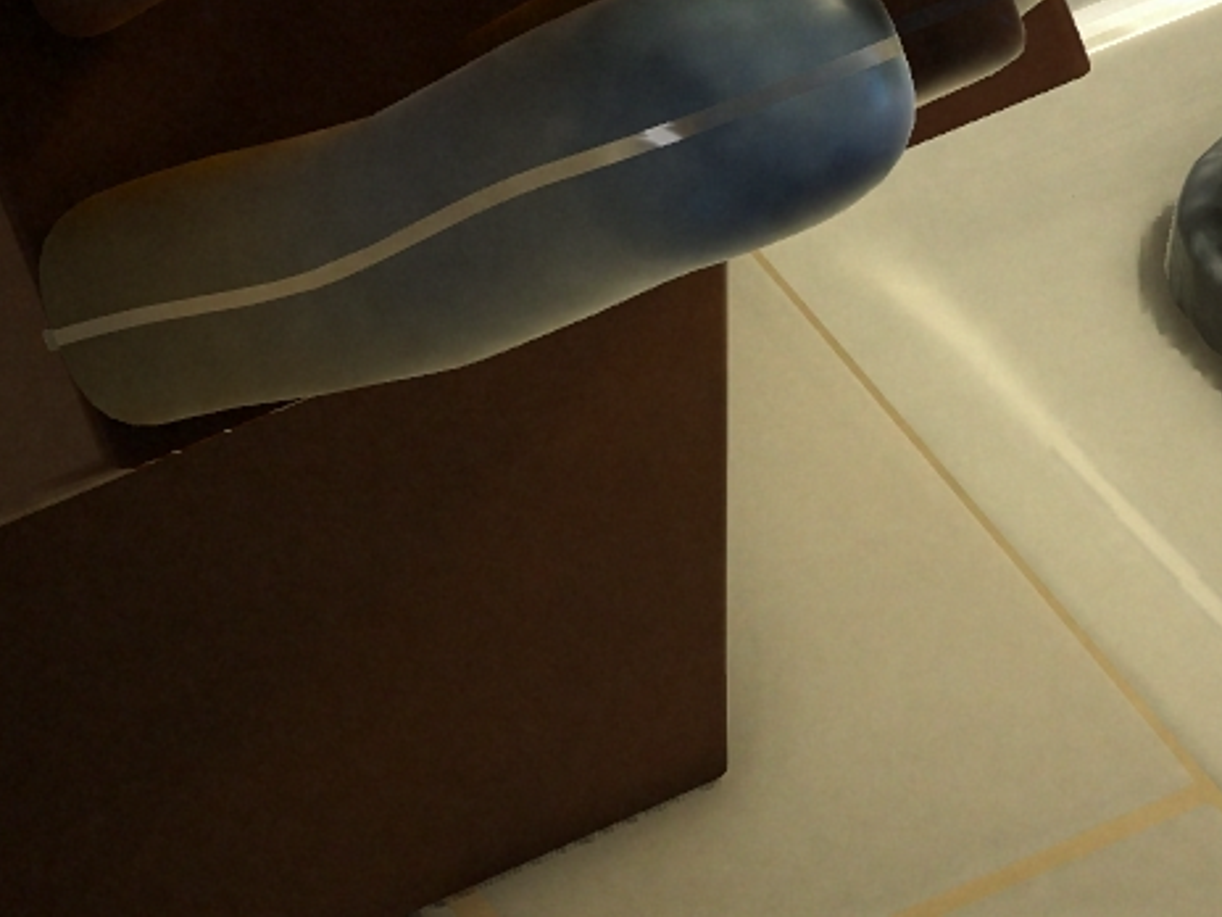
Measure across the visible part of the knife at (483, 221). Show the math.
True size ≈ 2.1 cm
Edge pixels: (431, 84), (529, 339)
Apparent size = √((529 − 431)² + (339 − 84)²) = 273 px
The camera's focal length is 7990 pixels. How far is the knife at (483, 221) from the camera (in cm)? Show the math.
Depth = focal length × true size / apparent size = 7990 × 2.1 / 273 = 61.5 cm
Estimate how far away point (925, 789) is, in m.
0.88
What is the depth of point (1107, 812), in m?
0.87
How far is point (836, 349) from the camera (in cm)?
92.8
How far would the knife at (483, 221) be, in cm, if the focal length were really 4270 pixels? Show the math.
Depth = focal length × true size / apparent size = 4270 × 2.1 / 273 = 32.8 cm
